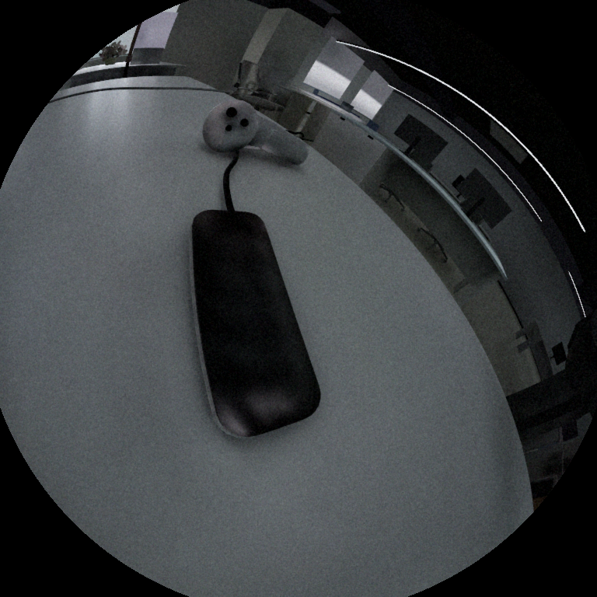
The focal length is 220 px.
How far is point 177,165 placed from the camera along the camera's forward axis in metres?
0.16

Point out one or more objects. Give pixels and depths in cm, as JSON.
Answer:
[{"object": "white hand controller", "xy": [228, 117], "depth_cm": 16.8}, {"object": "black rectangular box", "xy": [266, 341], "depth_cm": 9.3}, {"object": "black cable", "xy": [229, 206], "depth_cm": 13.9}]

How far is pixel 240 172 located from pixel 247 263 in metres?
0.14

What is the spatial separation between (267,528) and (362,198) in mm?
365

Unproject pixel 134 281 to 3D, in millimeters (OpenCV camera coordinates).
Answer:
(-90, -9, 97)

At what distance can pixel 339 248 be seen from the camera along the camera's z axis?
0.632 ft

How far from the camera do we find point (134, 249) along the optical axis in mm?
106

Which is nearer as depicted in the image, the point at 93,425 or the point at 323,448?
the point at 93,425

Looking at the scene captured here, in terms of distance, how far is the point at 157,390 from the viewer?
0.257 ft

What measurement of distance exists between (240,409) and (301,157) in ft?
0.89

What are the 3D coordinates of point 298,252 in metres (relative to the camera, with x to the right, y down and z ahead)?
(0.000, -0.035, 0.165)

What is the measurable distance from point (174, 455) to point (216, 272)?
0.09m

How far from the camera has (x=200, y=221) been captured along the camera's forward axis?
112 millimetres

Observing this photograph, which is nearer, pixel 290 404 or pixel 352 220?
pixel 290 404

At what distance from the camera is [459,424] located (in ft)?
0.48

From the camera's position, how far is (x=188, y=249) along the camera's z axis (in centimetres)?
12.4

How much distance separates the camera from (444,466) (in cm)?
11.6

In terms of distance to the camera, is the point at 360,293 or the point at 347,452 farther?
the point at 360,293
